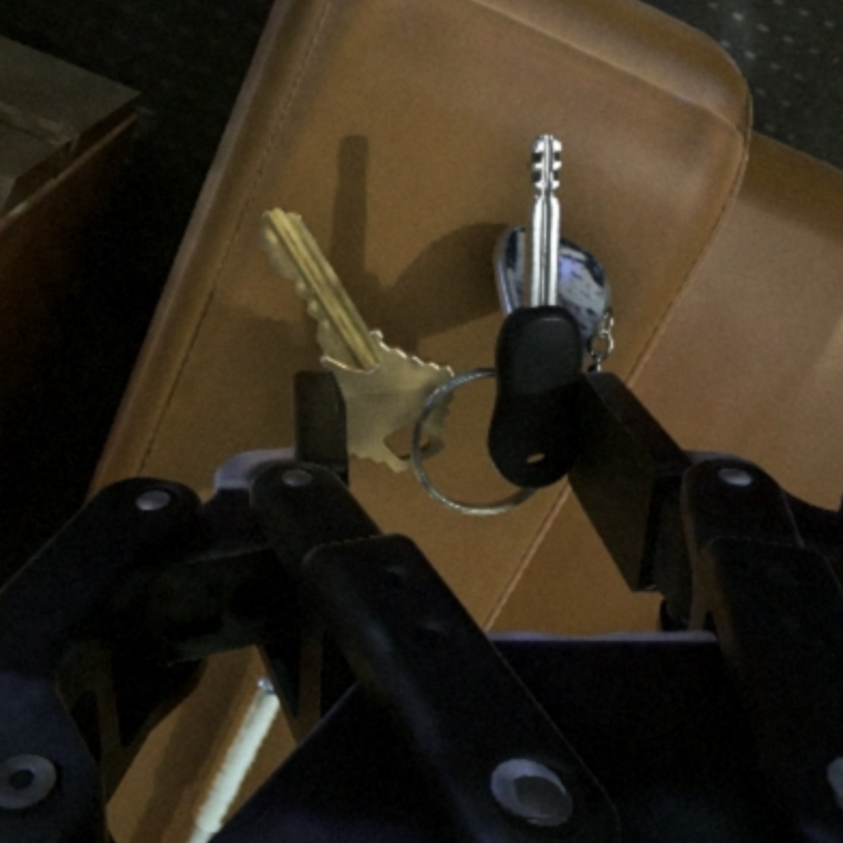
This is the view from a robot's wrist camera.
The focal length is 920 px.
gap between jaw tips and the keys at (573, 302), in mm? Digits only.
35
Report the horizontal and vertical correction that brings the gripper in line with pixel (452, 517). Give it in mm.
right by 10, then down by 45
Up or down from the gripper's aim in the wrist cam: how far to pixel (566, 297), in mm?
up by 16
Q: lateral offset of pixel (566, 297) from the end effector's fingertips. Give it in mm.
right by 25
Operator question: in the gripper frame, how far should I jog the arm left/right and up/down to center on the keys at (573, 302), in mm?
right by 26, then up by 15
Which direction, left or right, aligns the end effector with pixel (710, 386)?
right
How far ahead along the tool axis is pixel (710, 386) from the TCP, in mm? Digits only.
272
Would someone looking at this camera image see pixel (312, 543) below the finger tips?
yes
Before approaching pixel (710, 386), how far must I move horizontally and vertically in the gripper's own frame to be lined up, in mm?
right by 183, then down by 115
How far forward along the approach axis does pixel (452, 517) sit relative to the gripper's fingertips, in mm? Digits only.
38
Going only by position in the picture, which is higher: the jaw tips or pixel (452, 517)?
the jaw tips
